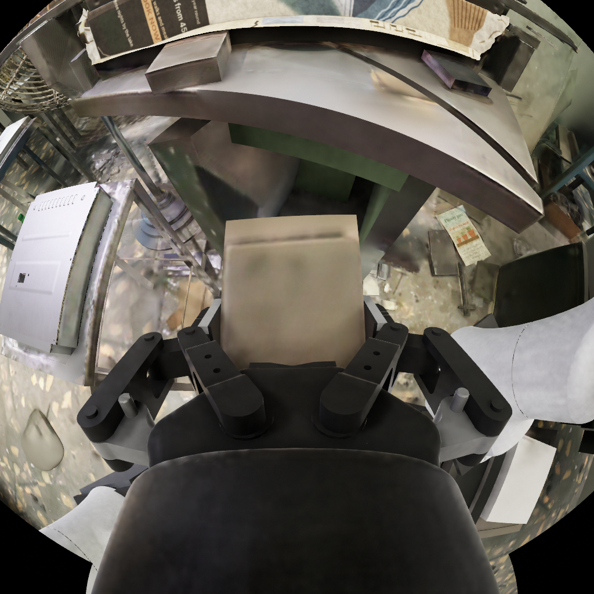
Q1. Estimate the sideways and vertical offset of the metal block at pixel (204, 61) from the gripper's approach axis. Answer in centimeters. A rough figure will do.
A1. 8 to the left, 21 up

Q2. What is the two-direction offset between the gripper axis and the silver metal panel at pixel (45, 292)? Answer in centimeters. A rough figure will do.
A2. 41 to the left, 4 down

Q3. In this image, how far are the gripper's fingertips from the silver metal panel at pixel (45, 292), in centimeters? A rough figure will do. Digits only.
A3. 43

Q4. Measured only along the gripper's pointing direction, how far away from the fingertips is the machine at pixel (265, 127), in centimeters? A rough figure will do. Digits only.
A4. 13

